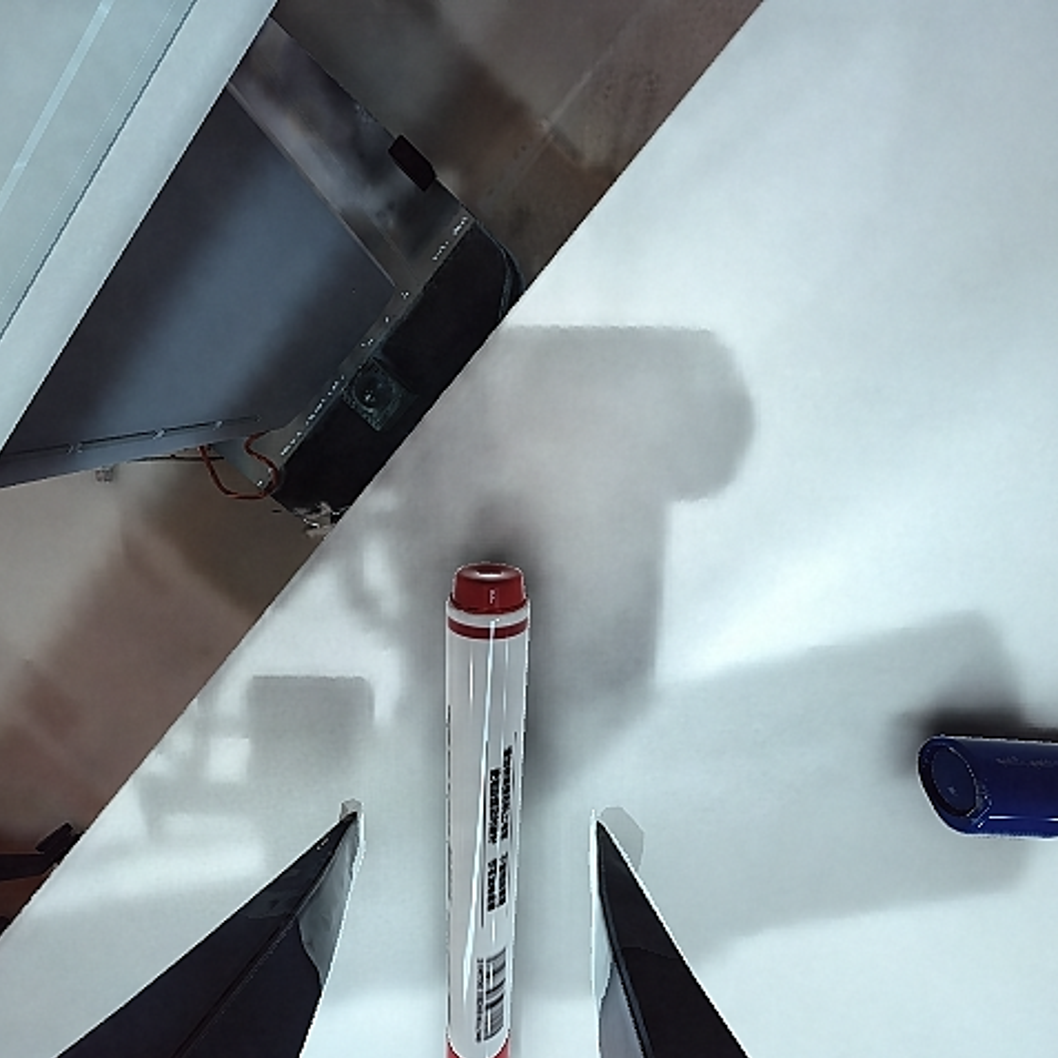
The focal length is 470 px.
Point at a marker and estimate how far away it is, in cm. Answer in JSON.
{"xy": [473, 957], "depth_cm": 9.9}
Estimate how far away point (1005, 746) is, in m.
0.090
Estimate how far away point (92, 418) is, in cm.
34.0
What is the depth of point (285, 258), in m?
0.379
